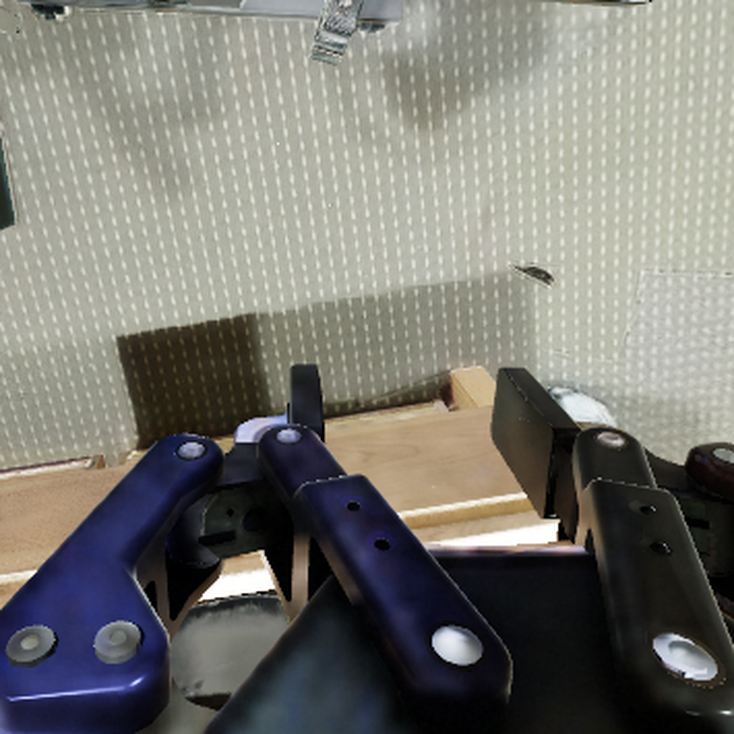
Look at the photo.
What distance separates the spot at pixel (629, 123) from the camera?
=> 116.2 cm
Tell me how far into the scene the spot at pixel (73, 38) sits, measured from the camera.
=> 93.8 cm
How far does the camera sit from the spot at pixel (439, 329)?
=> 125.4 cm
